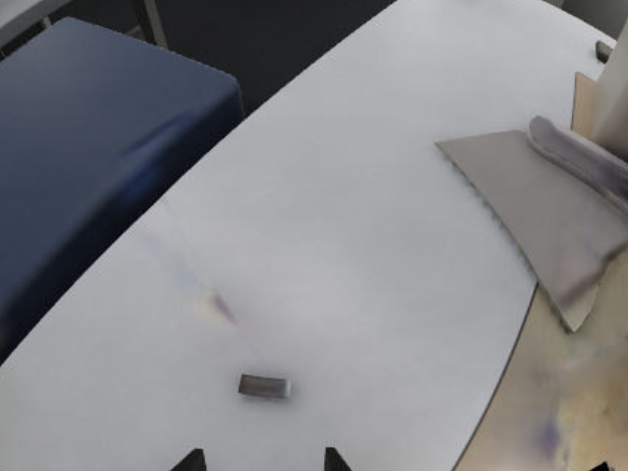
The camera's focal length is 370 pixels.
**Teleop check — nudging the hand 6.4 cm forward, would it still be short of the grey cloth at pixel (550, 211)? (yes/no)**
yes

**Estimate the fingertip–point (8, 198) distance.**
around 33 cm

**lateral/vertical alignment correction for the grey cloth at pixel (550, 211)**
right: 19 cm, then up: 7 cm

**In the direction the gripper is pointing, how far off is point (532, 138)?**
around 15 cm

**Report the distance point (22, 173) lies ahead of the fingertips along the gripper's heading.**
around 21 cm

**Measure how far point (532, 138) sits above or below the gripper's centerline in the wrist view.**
up: 13 cm

